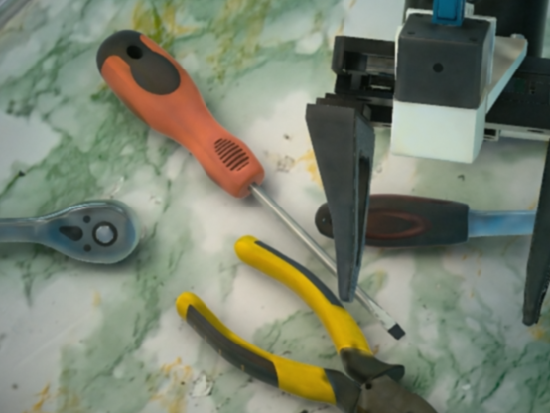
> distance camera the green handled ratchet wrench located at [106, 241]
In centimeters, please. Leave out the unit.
100.6
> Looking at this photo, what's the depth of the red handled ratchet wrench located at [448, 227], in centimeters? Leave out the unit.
100.2
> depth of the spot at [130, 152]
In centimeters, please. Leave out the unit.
105.4
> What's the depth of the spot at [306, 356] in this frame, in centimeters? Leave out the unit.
99.1
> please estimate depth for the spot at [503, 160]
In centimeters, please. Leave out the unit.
104.4
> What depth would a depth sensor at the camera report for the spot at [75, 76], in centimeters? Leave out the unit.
107.9
